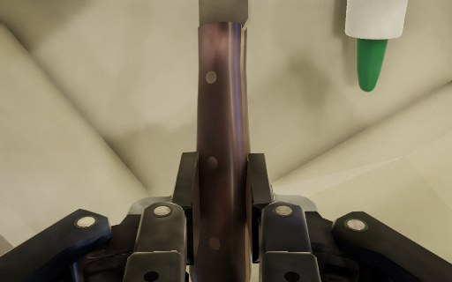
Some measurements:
How far into the scene is the white glue bottle located at (386, 14), counting from the camera?
(A) 30 cm
(B) 19 cm
Answer:
(B) 19 cm
For alignment with the white glue bottle located at (386, 14), what lateral step should the arm take?
(A) right by 7 cm
(B) left by 7 cm
Answer:
(A) right by 7 cm
